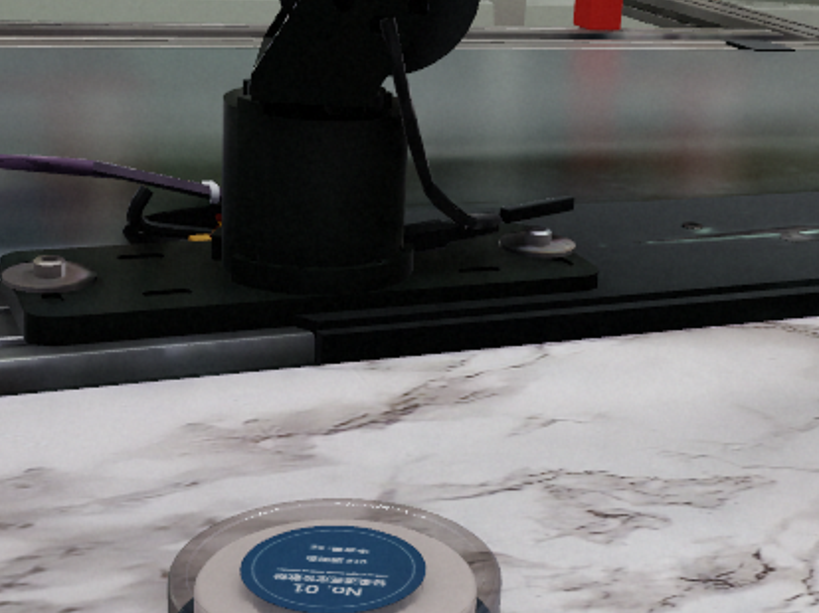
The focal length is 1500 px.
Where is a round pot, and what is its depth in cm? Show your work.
Pixel: (335, 594)
Edge pixels: (168, 612), (500, 612)
Size in pixels = 500 - 168 = 332 px
True size: about 6.0 cm
Distance from the camera = focal length * true size / size in pixels = 1500 * 6.0 / 332 = 27.1 cm
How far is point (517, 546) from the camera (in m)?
0.36
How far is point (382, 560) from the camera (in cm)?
29.1
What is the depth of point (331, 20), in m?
0.47
